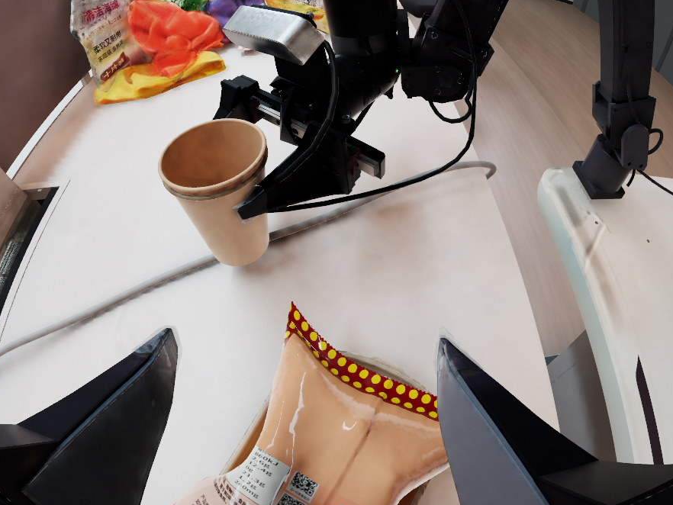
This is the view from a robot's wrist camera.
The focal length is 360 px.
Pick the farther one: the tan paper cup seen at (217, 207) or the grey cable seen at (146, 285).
The grey cable
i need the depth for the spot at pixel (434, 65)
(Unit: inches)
10.5 inches
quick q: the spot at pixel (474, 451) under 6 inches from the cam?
Yes
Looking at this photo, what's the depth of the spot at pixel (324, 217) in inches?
13.7 inches
